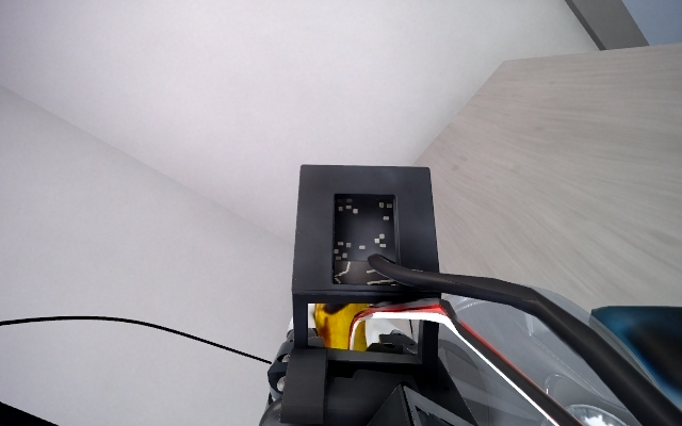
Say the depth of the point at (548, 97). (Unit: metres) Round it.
0.55m or so.
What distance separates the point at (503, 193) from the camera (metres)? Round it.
Around 0.52m.
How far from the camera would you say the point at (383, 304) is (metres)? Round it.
Approximately 0.07m.
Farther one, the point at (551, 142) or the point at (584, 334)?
The point at (551, 142), I'd say.
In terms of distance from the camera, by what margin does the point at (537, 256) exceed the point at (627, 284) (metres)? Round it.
Estimated 0.10m.
